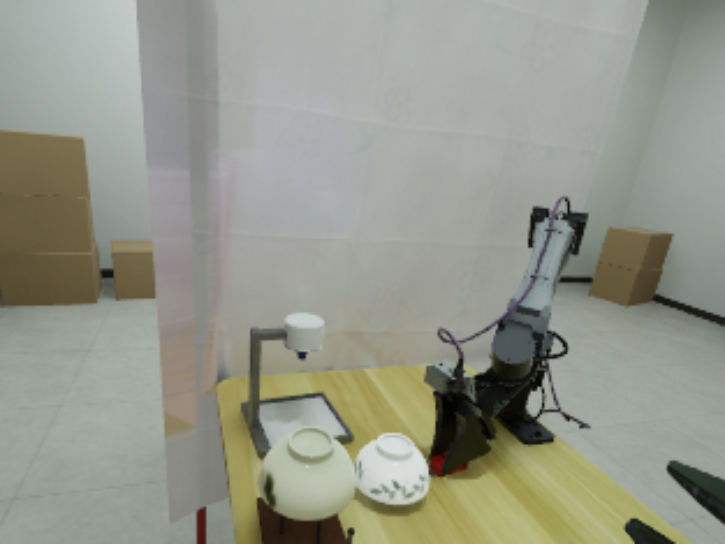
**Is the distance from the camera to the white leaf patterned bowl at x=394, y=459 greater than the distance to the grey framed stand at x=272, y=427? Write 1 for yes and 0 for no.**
0

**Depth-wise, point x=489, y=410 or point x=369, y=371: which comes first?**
point x=489, y=410

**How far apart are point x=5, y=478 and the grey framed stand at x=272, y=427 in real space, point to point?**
142.5 cm

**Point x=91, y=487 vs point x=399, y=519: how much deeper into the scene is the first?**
90.4 cm

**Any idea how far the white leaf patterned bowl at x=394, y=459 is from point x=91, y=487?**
144.4 cm

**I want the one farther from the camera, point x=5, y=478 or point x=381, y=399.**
point x=5, y=478

